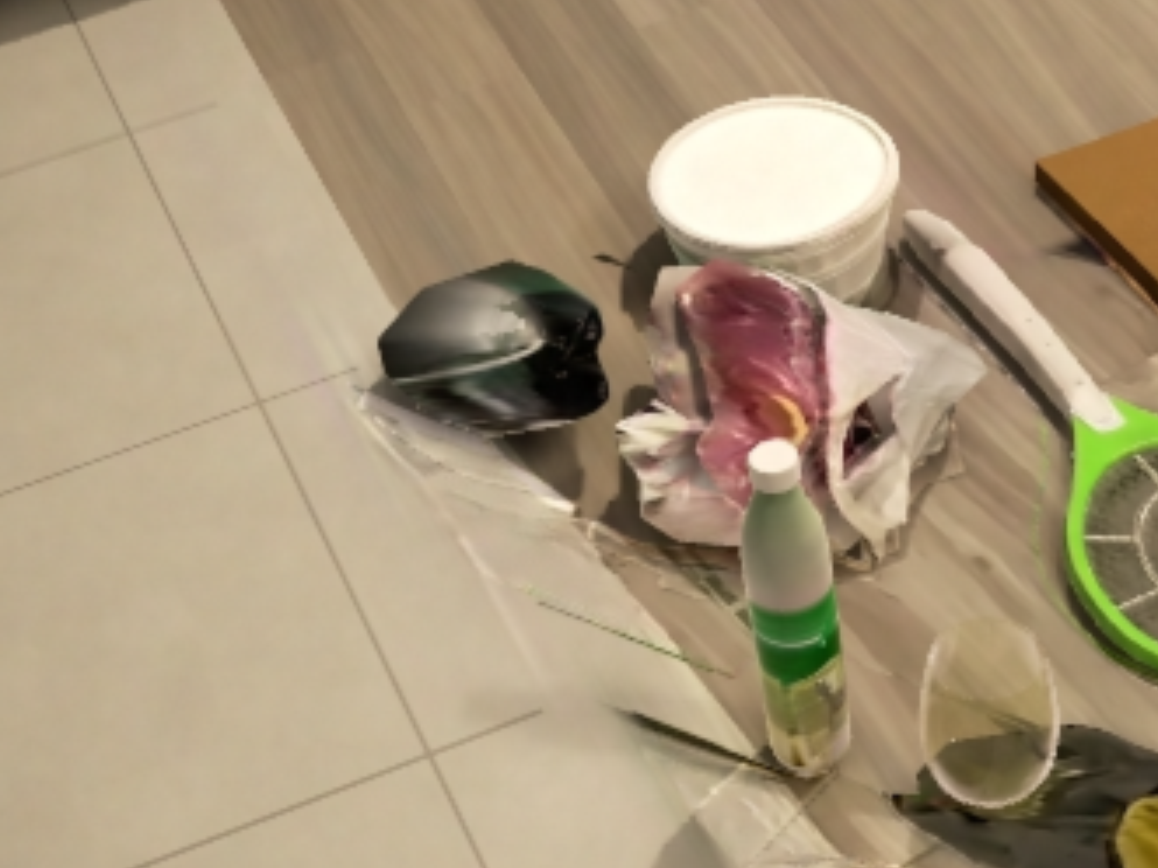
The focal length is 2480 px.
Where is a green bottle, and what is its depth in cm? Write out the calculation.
Pixel: (809, 603)
Edge pixels: (748, 613), (835, 601)
Apparent size = sqrt((835 - 748)**2 + (613 - 601)**2) = 88 px
Physical size ~ 5.3 cm
Depth = focal length * physical size / apparent size = 2480 * 5.3 / 88 = 149.4 cm
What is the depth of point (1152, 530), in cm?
167.9
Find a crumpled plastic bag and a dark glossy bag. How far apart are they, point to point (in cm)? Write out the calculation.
Crumpled plastic bag: pixel (841, 397), depth ~ 165.3 cm
Dark glossy bag: pixel (505, 334), depth ~ 175.3 cm
Gap in the image plane ~ 24.1 cm
Depth gap = 175.3 - 165.3 = 10.0 cm
Straight-line distance = sqrt(gap in the image plane**2 + depth gap**2) = sqrt(24.1**2 + 10.0**2) = 26.1 cm
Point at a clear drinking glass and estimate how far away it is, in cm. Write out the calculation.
Pixel: (1005, 673)
Edge pixels: (990, 616), (990, 808)
Apparent size = 808 - 616 = 192 px
Physical size ~ 11.9 cm
Depth = focal length * physical size / apparent size = 2480 * 11.9 / 192 = 153.7 cm
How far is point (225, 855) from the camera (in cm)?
159.6
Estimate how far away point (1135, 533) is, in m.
1.679
